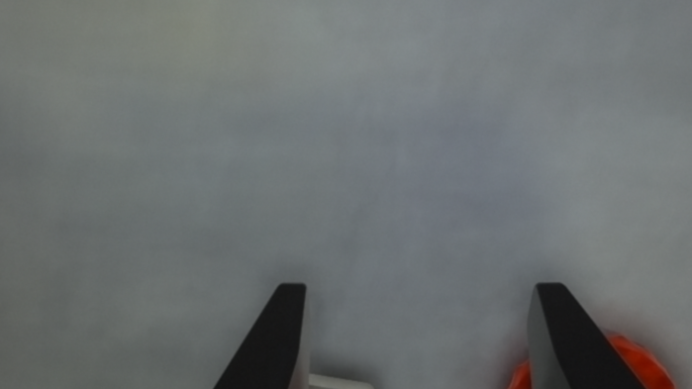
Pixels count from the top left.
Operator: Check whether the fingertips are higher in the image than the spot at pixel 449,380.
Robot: Yes.
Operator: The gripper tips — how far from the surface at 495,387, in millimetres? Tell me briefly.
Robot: The surface at 495,387 is 44 mm away.
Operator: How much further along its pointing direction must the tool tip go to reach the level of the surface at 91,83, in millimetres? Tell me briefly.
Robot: I'd say 43 mm.
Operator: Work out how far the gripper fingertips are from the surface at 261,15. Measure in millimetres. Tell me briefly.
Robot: Estimated at 57 mm.
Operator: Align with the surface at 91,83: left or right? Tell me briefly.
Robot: Left, no doubt.
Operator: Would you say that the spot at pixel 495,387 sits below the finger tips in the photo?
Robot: Yes.
